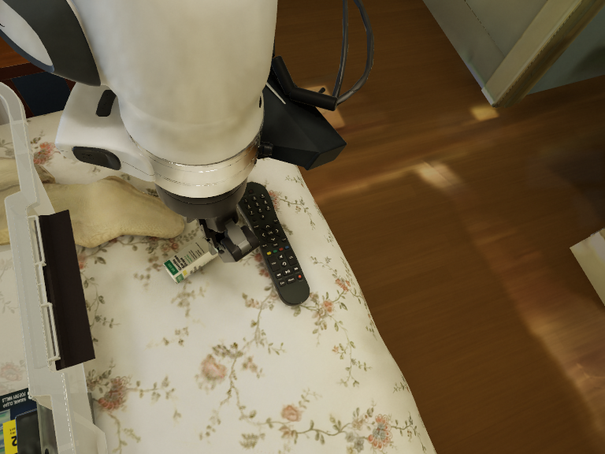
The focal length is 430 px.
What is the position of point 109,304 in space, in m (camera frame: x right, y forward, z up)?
(-0.247, 0.552, -0.099)

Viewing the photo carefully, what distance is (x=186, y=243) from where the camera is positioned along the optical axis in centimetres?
59.9

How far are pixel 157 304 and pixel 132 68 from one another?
42.6 centimetres

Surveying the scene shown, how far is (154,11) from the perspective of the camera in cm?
15.9

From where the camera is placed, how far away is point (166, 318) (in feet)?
1.83

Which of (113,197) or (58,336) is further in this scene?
(113,197)

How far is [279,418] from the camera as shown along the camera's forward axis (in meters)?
0.52

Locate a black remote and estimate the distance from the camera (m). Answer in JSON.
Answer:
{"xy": [291, 293], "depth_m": 0.572}

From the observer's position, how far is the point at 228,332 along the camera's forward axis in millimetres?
560

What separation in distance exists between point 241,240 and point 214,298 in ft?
0.72

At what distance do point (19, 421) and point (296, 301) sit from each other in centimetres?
32.2

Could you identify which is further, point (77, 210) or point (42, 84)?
point (42, 84)

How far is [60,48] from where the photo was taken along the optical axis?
0.20 metres

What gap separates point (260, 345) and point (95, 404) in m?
0.20

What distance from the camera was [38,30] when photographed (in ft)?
0.64

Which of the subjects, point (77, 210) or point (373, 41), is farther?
point (77, 210)

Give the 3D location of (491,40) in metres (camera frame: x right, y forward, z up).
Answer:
(0.810, 1.841, 0.797)

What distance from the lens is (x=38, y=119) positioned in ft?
2.14
